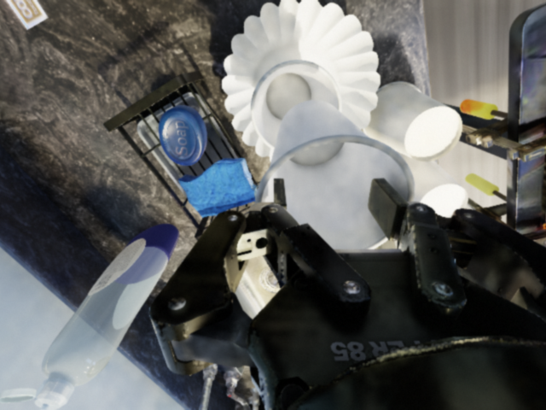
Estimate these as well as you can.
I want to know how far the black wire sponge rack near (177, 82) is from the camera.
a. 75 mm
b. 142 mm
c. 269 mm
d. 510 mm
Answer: c. 269 mm
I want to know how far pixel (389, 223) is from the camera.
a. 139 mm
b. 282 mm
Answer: a. 139 mm
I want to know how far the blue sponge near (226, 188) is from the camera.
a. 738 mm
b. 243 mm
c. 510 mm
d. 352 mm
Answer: d. 352 mm
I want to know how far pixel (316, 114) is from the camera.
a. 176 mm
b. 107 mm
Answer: a. 176 mm
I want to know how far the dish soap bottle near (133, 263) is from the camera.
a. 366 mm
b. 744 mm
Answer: a. 366 mm
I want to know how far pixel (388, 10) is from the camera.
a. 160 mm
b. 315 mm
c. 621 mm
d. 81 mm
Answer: b. 315 mm
